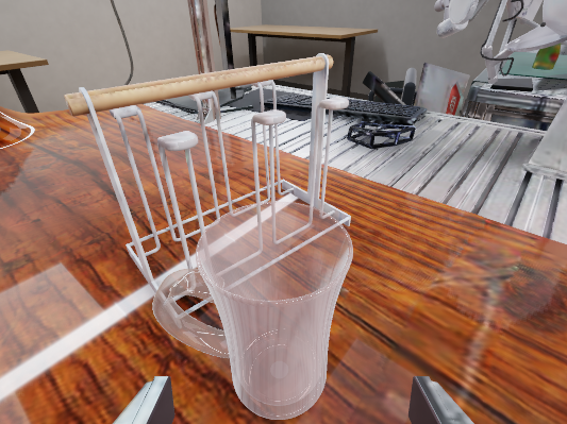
end effector to the clear cup @ x=299, y=270 axial ... 84 mm
shift to point the fingers at the white cup rack @ x=96, y=100 ... 132 mm left and 121 mm up
sideways offset of the clear cup @ x=299, y=270 from fingertips ... 8 mm right
Up/down to aim the jaws at the surface at x=559, y=393 (camera frame) ... Down
end effector lateral offset to the surface at x=559, y=393 ... 197 mm right
the surface at x=501, y=323 left or right of hand ... Right
